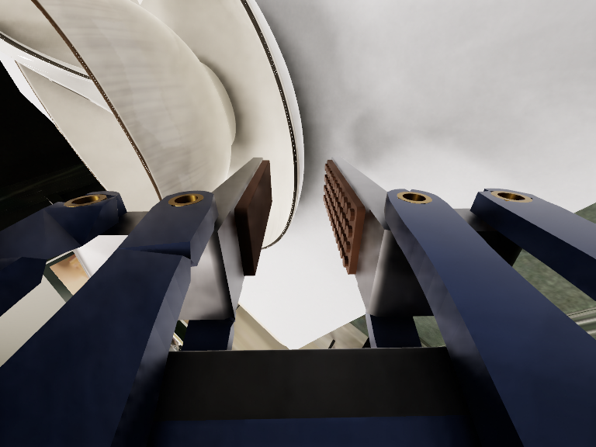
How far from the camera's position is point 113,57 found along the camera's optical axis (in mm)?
70

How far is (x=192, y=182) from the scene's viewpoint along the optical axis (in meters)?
0.098

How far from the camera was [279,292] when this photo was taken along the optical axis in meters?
0.267

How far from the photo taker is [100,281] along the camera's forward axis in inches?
0.86

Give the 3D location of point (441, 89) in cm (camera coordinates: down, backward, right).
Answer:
(-5.0, -8.3, 5.4)

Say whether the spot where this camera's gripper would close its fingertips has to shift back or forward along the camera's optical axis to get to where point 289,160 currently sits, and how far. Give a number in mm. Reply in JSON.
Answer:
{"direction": "forward", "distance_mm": 27}

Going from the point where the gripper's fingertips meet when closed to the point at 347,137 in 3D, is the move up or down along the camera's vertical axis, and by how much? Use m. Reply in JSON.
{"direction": "up", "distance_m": 0.026}

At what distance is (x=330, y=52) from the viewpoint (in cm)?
9.8

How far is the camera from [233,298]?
50mm

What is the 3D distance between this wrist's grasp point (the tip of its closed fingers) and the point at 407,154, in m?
0.052

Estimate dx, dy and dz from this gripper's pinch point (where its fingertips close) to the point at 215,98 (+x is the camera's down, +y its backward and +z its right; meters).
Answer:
(-0.041, -0.004, -0.039)

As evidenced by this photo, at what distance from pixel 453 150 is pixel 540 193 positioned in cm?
3.4

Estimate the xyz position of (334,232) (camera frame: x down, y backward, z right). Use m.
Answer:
(0.003, -0.074, 0.012)

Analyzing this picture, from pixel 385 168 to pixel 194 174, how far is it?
0.297ft

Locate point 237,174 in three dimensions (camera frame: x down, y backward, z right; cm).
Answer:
(-1.6, -7.3, -2.0)

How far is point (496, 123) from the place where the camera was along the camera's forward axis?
0.079 metres

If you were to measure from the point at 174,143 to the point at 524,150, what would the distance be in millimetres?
128

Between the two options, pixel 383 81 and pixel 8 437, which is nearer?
pixel 8 437

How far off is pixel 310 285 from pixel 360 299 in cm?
5.3

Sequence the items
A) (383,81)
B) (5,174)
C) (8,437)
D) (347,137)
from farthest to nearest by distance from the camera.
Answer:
(5,174)
(347,137)
(383,81)
(8,437)

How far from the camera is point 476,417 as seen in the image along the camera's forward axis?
15mm

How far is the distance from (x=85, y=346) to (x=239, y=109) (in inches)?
5.66

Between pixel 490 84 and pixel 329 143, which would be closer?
pixel 490 84

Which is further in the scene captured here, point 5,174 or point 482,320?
point 5,174

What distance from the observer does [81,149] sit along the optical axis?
14.5 cm

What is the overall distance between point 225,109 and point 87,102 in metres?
0.091

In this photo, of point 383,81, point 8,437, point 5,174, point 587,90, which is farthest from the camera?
point 5,174
